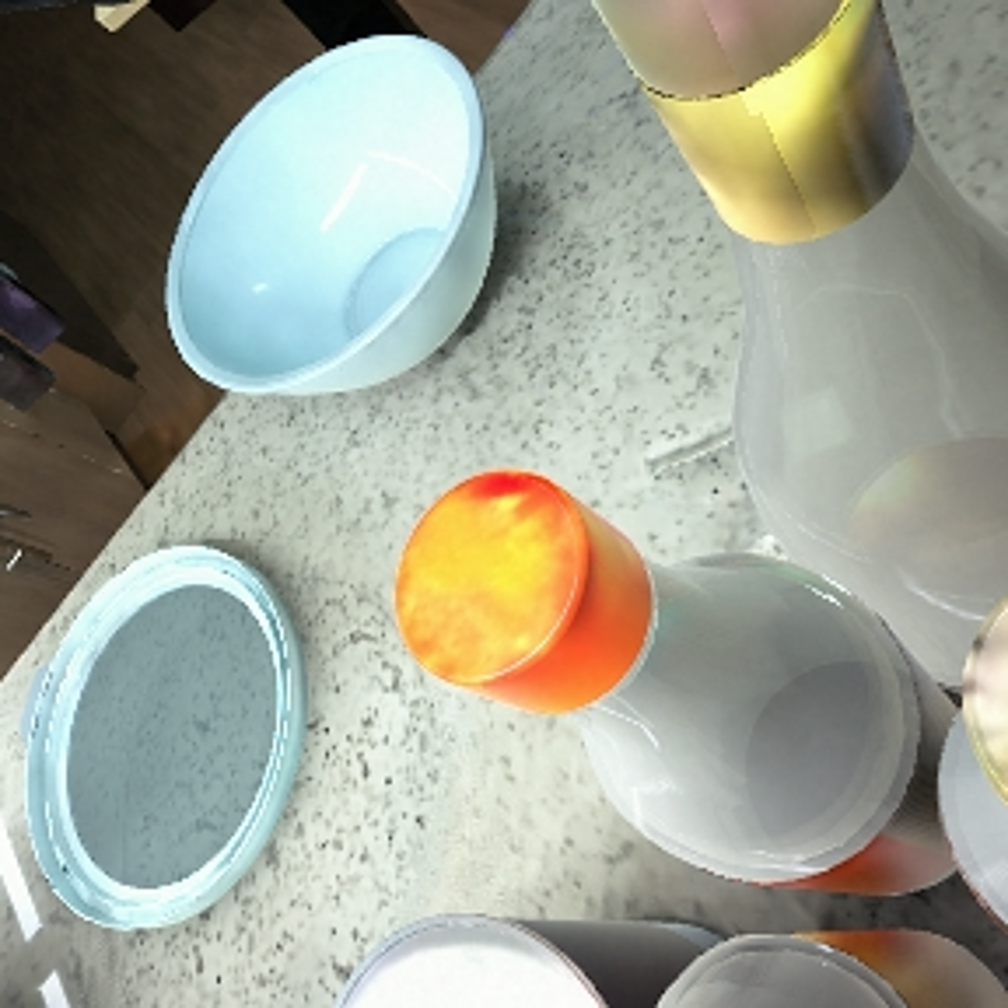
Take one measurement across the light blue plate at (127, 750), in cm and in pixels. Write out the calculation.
Physical span ≈ 19.2 cm
Edge pixels: (164, 550), (164, 927)
Span in the image = 927 − 550 = 377 px
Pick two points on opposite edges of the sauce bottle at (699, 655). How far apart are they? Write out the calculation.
Physical span ≈ 5.9 cm
Edge pixels: (640, 829), (734, 553)
Span in the image = √((734 − 640)² + (829 − 553)²) = 292 px
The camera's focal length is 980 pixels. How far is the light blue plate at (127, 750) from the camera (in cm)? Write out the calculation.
Depth = focal length × physical span / span in the image = 980 × 19.2 / 377 = 49.9 cm
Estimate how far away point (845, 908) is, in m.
0.31
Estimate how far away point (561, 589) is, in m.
0.12
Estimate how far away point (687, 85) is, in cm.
11.8
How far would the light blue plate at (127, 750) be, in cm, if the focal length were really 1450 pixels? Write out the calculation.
Depth = focal length × physical span / span in the image = 1450 × 19.2 / 377 = 73.8 cm
